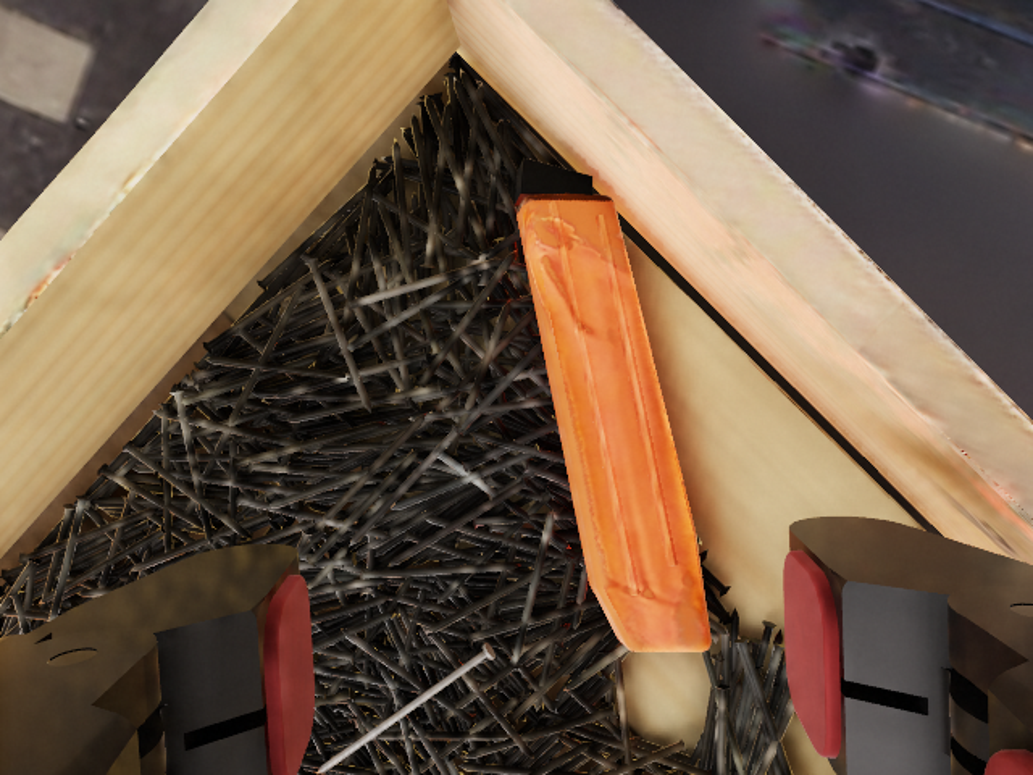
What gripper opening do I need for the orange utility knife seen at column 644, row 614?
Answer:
I'd put it at 1.2 inches.
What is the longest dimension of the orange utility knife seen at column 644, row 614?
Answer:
around 5.4 inches
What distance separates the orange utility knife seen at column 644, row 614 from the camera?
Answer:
About 7.7 inches from the camera.
